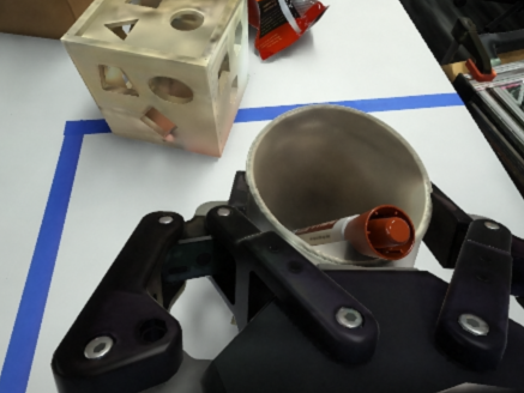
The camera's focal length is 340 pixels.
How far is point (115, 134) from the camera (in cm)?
42.6
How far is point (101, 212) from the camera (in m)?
0.368
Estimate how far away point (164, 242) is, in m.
0.101
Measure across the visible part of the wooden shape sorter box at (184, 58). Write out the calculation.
Physical span ≈ 20.8 cm
Opposite edges: (66, 33), (249, 72)
Apparent span = sqrt((249 - 66)^2 + (72 - 33)^2) = 187 px
